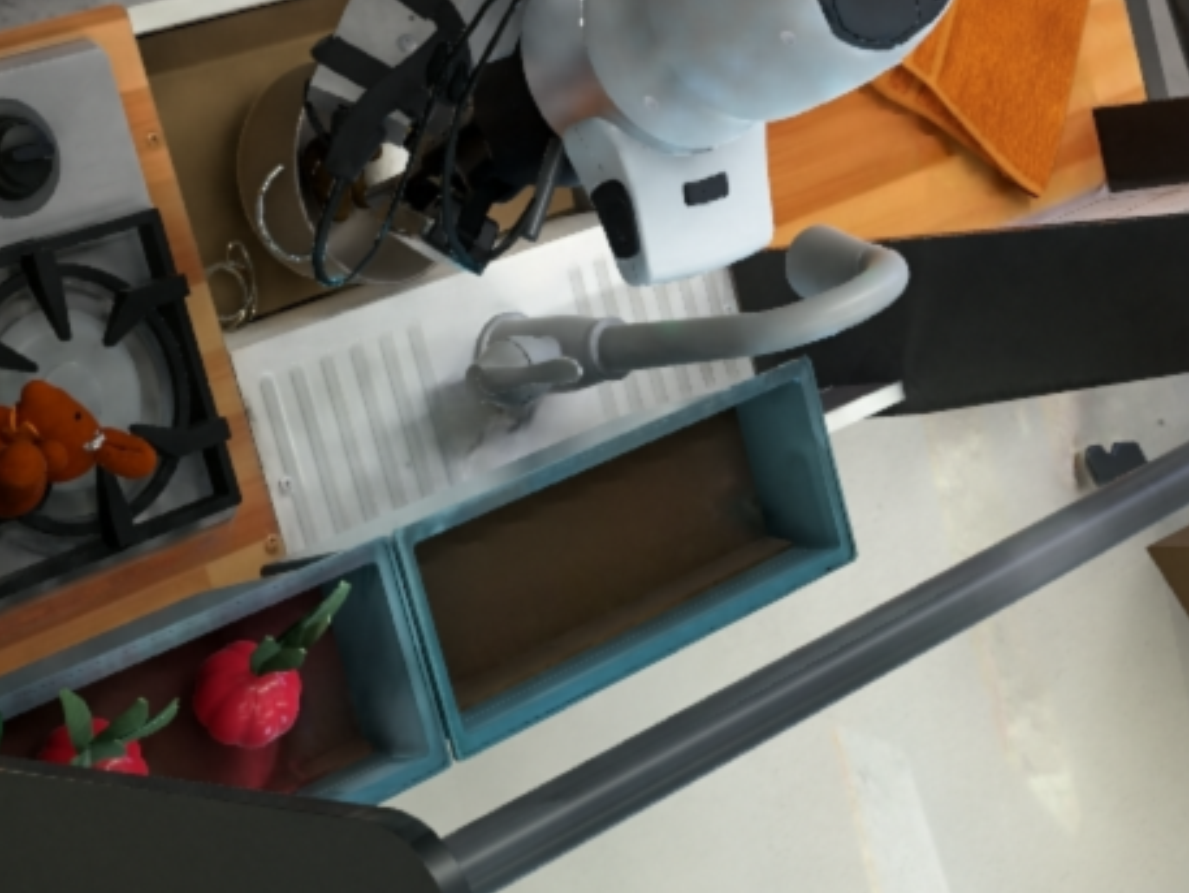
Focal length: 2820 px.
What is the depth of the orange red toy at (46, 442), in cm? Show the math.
True size ≈ 4.5 cm
Opposite edges: (28, 382), (59, 483)
Size in the image = sqrt((59 - 28)^2 + (483 - 382)^2) = 106 px
Depth = focal length * true size / size in the image = 2820 * 4.5 / 106 = 119.7 cm
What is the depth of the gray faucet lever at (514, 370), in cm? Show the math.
True size ≈ 5.1 cm
Opposite edges: (468, 392), (561, 349)
Size in the image = sqrt((561 - 468)^2 + (392 - 349)^2) = 102 px
Depth = focal length * true size / size in the image = 2820 * 5.1 / 102 = 141.0 cm
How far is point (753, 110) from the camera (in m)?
1.001
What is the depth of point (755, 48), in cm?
96.3
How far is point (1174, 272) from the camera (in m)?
1.323
